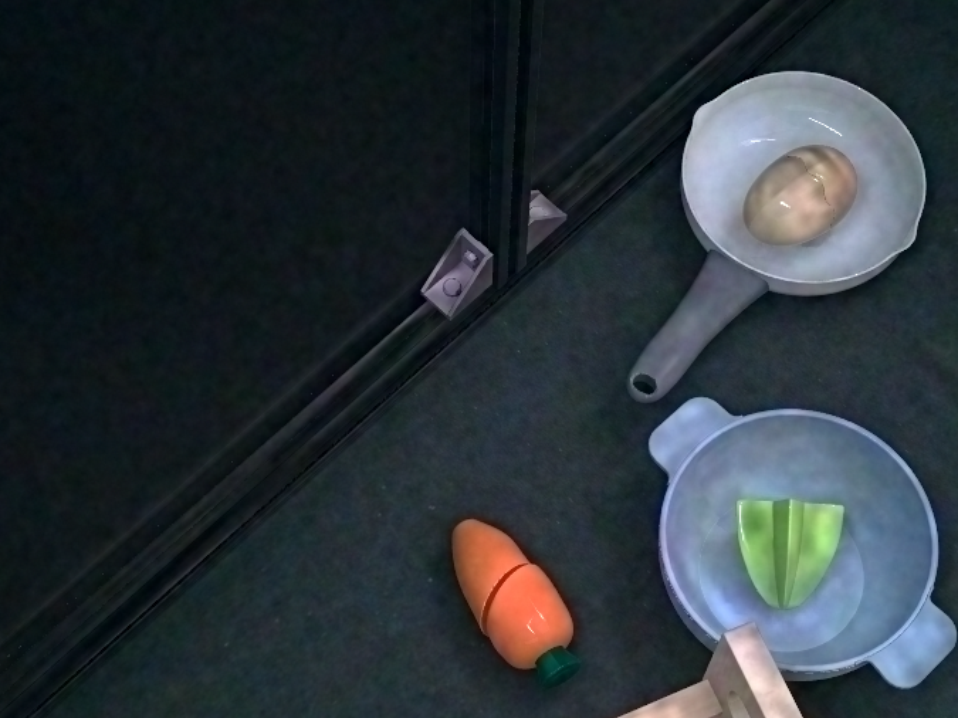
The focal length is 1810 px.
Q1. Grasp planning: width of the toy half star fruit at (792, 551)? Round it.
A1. 4 cm

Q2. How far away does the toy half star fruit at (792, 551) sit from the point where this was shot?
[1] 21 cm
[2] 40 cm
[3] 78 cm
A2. [3]

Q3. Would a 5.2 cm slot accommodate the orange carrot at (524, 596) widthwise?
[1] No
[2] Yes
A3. [2]

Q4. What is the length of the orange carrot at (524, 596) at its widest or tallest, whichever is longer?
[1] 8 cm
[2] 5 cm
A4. [2]

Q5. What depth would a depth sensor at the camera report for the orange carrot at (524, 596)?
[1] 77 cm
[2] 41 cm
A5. [1]

